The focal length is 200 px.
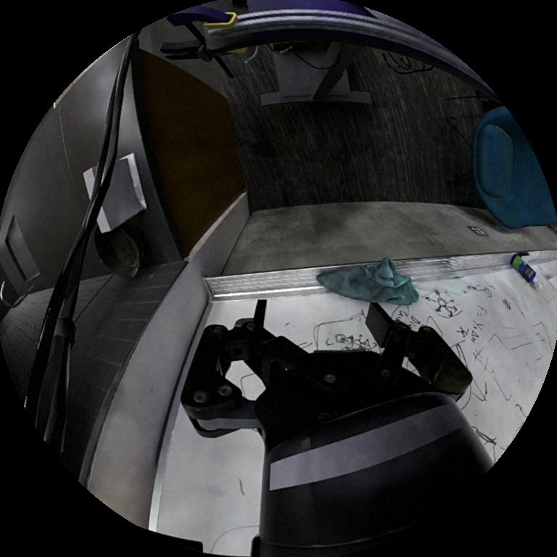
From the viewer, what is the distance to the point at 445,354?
7.8 centimetres

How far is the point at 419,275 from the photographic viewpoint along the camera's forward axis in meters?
0.466

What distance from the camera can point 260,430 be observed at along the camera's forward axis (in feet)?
0.210

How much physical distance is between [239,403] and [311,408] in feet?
0.089

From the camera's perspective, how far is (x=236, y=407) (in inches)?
2.49

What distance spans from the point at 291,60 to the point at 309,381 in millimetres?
1215

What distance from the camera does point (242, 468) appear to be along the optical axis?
19.5cm

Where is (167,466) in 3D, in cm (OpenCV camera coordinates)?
(-18.9, 32.1, 18.5)

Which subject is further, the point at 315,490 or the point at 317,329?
the point at 317,329

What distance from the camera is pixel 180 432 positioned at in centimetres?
24.3

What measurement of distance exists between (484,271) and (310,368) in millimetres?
790

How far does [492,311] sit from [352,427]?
2.084ft

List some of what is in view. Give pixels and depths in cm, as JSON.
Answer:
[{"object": "teal cloth", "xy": [378, 282], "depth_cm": 40.0}, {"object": "blue chair", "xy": [479, 182], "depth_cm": 58.4}]

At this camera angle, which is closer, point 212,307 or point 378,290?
point 378,290

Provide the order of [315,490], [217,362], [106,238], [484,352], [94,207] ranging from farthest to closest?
1. [106,238]
2. [484,352]
3. [217,362]
4. [94,207]
5. [315,490]

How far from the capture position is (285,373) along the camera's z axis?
8.0cm

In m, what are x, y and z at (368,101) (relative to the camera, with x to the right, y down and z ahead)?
(0.466, -0.924, 0.648)

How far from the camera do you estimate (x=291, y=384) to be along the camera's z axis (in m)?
0.072
